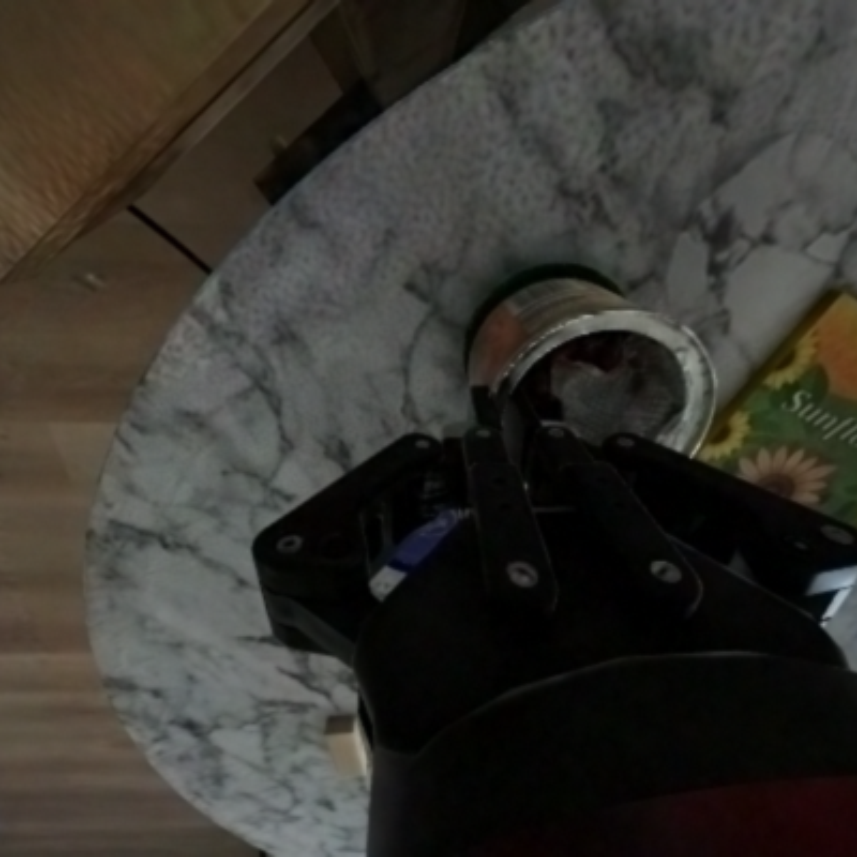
Side offset from my fingertips to the wooden block in metres?
left: 0.098 m
Should the gripper go up or down in the onboard camera view so it's aimed squarely at the wooden block?
down
distance camera the wooden block
Give it in metres.
0.372 m
